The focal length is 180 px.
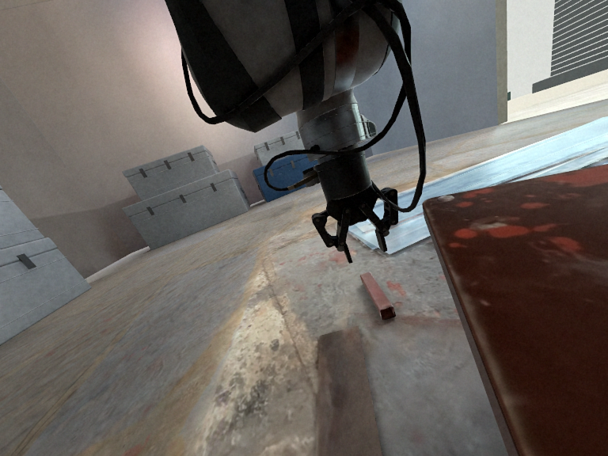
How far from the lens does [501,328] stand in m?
0.079

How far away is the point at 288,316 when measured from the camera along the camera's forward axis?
0.410 metres

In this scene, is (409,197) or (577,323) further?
(409,197)

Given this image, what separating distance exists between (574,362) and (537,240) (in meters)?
0.080

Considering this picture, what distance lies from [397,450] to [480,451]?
7.2cm

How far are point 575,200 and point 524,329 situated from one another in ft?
0.429

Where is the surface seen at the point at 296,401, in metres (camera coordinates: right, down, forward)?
(-0.010, 0.242, 0.255)

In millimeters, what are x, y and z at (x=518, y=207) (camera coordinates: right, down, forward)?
(170, -17, 146)

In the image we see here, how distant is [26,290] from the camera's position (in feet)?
3.618

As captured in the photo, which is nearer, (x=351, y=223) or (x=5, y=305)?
(x=351, y=223)

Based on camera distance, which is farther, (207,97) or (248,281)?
(248,281)

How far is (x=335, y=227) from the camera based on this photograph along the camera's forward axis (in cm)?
79.8

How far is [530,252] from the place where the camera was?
0.348 ft

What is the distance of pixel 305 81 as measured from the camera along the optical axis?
0.490 feet

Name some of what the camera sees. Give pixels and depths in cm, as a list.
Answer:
- reddish square metal tube (378, 295): 34.1 cm
- long metal panel (590, 150): 57.7 cm
- brown rectangular plate (336, 377): 26.2 cm

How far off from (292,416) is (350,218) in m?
0.284

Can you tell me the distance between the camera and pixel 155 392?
351 millimetres

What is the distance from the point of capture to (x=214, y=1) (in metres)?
0.113
